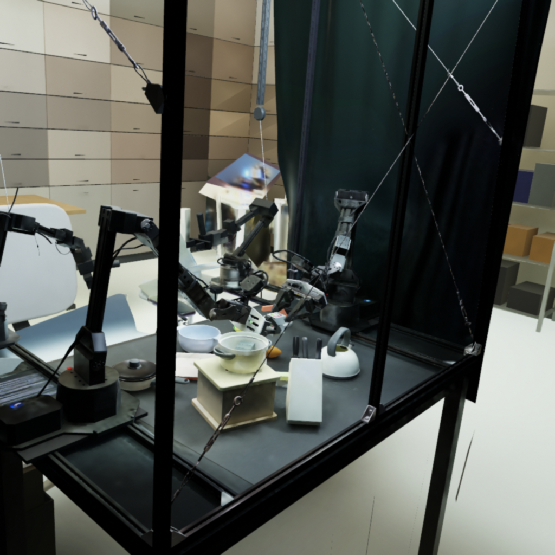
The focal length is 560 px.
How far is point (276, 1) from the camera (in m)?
2.084
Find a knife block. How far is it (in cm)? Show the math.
Location: (305, 379)
Edge pixels: (303, 424), (305, 358)
Size in the image = √((305 - 303)² + (424 - 358)²) = 66 px
Real size ≈ 14.6 cm
Distance from the camera = focal length × real size / size in the image = 560 × 14.6 / 66 = 123.9 cm
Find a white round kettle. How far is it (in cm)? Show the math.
Location: (338, 361)
Edge pixels: (337, 330), (341, 380)
Size in the image = √((341 - 337)² + (380 - 330)²) = 50 px
Real size ≈ 13.3 cm
Distance from the camera = focal length × real size / size in the image = 560 × 13.3 / 50 = 149.0 cm
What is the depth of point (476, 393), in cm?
178.7
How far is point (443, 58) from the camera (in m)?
1.694
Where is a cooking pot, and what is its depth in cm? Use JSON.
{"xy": [230, 359], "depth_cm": 124.1}
